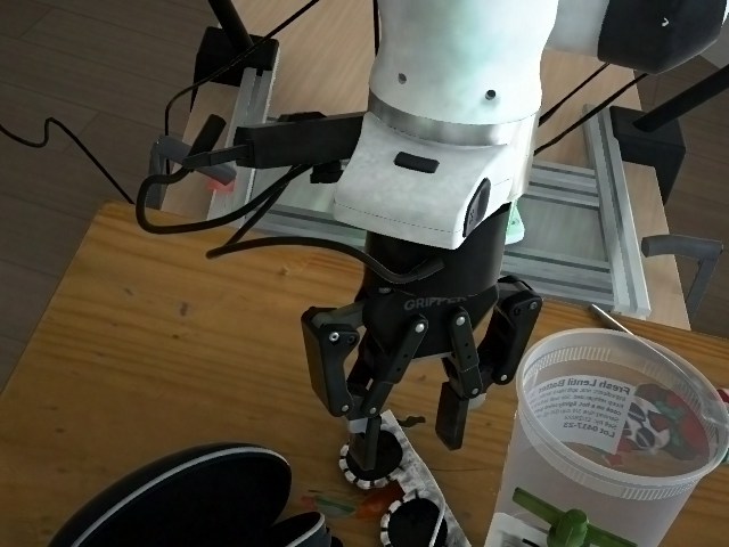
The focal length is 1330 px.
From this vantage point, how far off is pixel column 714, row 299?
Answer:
2662mm
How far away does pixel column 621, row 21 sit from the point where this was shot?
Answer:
680mm
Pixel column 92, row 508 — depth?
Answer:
675mm
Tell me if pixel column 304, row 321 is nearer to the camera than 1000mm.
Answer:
yes
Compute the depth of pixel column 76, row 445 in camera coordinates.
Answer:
802mm
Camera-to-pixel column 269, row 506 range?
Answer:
772mm
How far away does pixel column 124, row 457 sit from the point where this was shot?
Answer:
801mm
